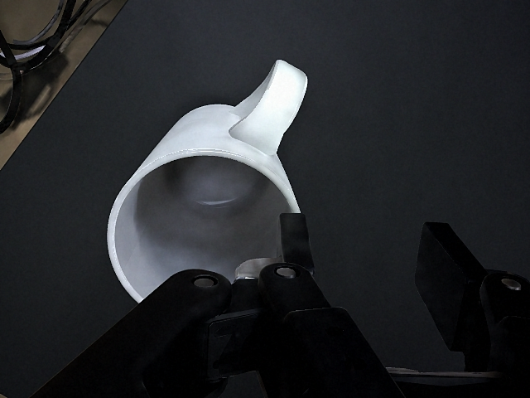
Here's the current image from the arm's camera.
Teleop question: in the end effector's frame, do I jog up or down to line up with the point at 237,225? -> down
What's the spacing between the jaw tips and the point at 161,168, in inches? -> approx. 7.4 inches
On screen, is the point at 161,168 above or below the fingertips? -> above
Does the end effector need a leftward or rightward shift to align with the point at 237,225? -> left
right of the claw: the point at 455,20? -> yes
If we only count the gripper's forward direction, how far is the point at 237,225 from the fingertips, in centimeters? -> approx. 15.2 centimeters
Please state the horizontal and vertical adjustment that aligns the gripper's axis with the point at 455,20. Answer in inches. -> 3.3 inches right, 2.3 inches up
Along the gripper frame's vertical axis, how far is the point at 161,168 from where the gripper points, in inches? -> 1.0 inches down
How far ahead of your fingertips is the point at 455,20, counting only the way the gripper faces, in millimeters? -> approx. 188 millimeters
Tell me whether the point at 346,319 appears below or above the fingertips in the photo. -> below
